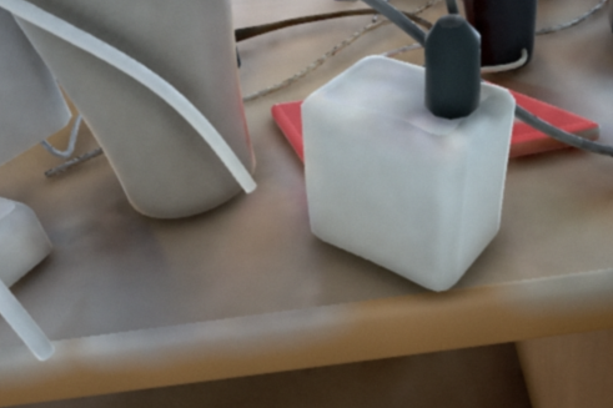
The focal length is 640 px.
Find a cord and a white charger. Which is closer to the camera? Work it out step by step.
Cord: at (246, 99), depth ≈ 31.3 cm
White charger: at (398, 171), depth ≈ 17.9 cm
Compare the depths: 17.9 < 31.3
Closer to the camera: white charger
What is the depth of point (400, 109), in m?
0.181
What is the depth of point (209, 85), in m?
0.220
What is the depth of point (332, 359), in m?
0.207
